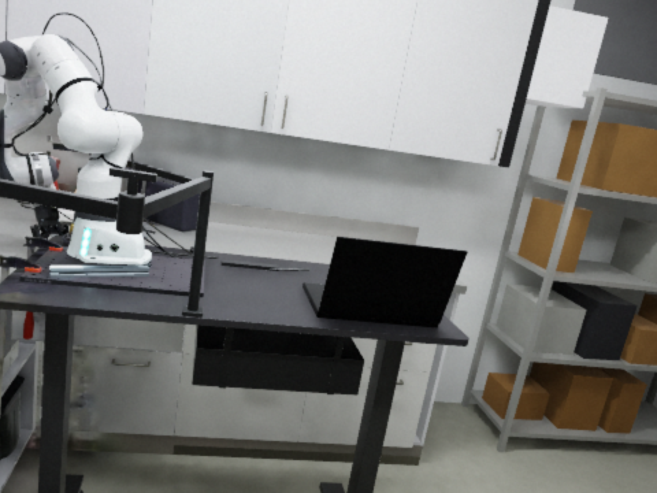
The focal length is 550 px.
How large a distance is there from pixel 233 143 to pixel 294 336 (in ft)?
4.368

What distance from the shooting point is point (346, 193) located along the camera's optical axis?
2.804 m

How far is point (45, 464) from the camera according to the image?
1585 millimetres

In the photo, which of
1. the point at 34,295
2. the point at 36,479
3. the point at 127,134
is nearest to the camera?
the point at 34,295

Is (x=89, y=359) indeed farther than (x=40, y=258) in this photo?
Yes

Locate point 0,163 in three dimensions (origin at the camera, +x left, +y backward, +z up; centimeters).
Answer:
(101.0, -162.9, 25.5)

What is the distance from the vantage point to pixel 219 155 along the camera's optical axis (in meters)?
2.625

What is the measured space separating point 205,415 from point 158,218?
897 mm

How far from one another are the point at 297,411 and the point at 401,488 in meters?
0.568

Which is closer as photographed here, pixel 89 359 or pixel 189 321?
pixel 189 321

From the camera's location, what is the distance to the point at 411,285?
1.424 meters

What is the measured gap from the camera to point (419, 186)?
287.1cm

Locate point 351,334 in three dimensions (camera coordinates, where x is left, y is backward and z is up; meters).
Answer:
(-0.057, -1.395, -0.224)

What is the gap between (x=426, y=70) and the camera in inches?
93.93

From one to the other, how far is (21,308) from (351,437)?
165.5 cm

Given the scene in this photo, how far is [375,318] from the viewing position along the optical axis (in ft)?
4.792

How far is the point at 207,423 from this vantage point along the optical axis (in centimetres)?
231.1
